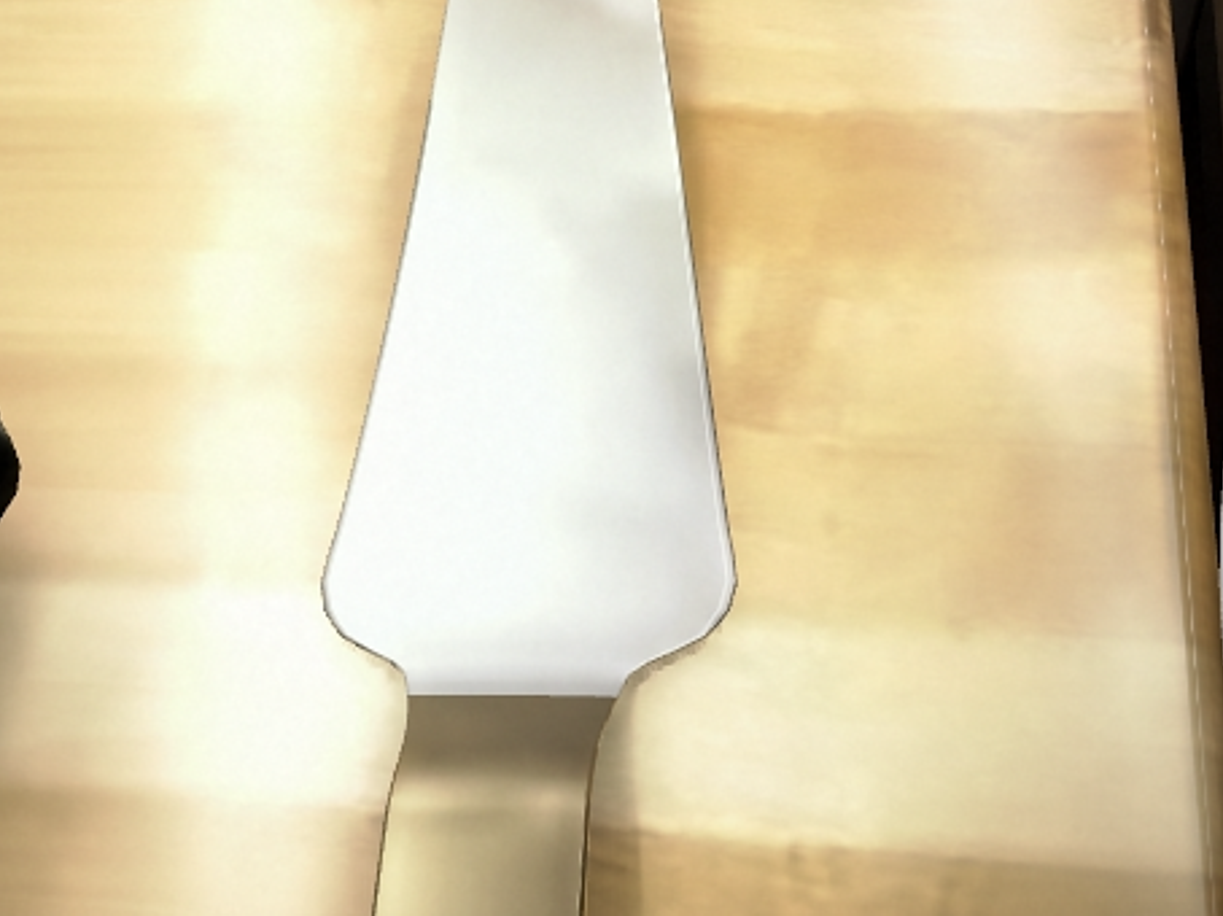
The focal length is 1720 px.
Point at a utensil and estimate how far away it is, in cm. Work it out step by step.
Pixel: (502, 375)
Edges: (360, 431), (715, 431)
Span in pixels = 715 − 360 = 355 px
Physical span ≈ 4.6 cm
Distance = focal length × physical span / span in pixels = 1720 × 4.6 / 355 = 22.3 cm
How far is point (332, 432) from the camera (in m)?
0.227
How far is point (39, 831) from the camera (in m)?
0.204
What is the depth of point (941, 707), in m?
0.195
